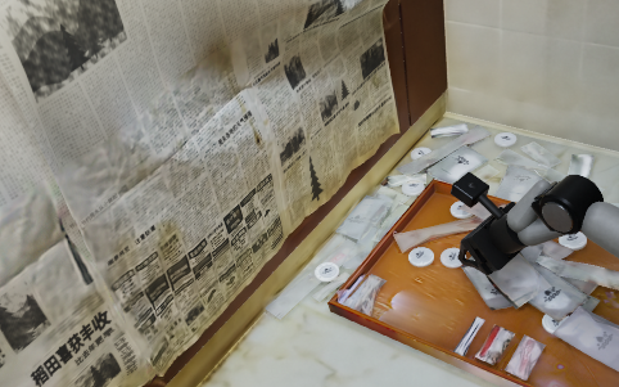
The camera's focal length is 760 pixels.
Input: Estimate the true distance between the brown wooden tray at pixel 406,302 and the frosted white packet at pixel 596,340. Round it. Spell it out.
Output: twenty-nine centimetres
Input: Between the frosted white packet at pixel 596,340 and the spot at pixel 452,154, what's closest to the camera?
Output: the frosted white packet at pixel 596,340
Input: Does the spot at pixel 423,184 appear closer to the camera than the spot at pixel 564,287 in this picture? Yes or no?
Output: no
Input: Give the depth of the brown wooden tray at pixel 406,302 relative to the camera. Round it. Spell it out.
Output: one hundred twenty-four centimetres
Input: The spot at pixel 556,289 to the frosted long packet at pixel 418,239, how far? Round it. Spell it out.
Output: twenty-five centimetres
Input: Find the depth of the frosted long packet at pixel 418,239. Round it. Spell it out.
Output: one hundred thirty-three centimetres
